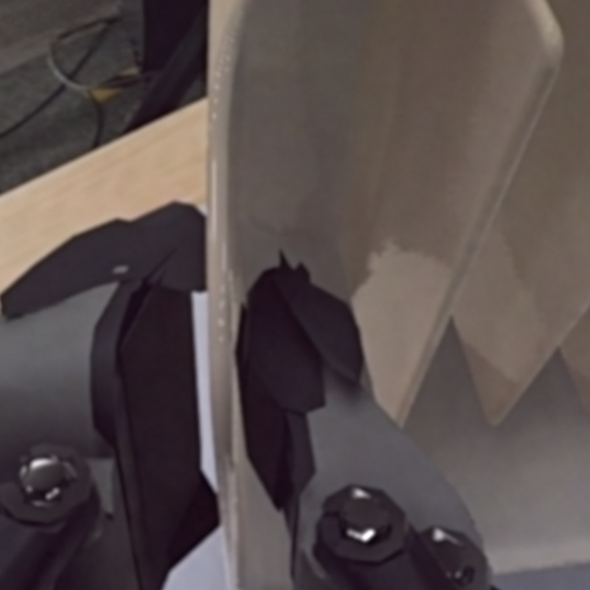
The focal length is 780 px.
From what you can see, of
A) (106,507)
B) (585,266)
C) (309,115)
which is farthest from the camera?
(309,115)

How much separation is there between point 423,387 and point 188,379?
4.39 inches

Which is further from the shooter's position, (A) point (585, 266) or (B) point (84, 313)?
(A) point (585, 266)

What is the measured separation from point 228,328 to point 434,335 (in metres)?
0.070

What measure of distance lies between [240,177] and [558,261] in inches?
3.15

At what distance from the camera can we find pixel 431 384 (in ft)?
0.685

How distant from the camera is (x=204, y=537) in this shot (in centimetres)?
11.9

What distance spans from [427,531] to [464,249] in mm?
47

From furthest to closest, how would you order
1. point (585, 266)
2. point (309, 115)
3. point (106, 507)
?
1. point (309, 115)
2. point (585, 266)
3. point (106, 507)

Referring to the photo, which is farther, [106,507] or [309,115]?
[309,115]

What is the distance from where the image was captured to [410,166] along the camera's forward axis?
0.467 feet

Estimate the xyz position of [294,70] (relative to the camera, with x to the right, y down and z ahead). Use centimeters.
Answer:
(0.0, -4.9, 16.8)

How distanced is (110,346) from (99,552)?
0.021 m

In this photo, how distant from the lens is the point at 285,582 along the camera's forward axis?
0.596ft

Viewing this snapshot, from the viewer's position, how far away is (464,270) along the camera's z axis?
0.125m

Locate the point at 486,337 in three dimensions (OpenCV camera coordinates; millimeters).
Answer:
(44, 10, 190)

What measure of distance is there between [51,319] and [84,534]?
0.023 m

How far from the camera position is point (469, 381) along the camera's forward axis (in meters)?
0.210

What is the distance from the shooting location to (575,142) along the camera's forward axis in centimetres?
13.9

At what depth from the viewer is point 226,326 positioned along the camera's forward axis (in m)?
0.082

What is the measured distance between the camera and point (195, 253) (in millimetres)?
92

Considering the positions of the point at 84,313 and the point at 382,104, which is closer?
the point at 84,313

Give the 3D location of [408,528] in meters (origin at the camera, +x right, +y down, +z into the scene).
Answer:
(0.011, 0.024, 0.081)
